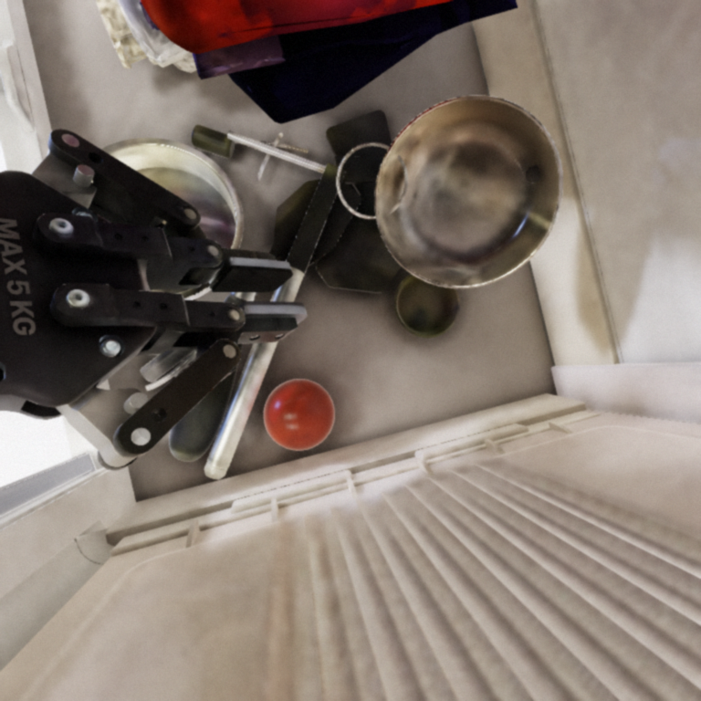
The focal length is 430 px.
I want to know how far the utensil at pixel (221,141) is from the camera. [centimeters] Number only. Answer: 24.6
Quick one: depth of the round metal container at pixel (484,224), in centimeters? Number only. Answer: 22.1
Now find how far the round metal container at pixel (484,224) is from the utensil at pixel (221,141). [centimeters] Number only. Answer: 15.6
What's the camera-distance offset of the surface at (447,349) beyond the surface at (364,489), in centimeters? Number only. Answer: 7.5
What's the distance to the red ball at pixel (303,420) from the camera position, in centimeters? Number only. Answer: 22.2
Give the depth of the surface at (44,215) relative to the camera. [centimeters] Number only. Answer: 13.7
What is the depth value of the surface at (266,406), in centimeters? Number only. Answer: 23.1
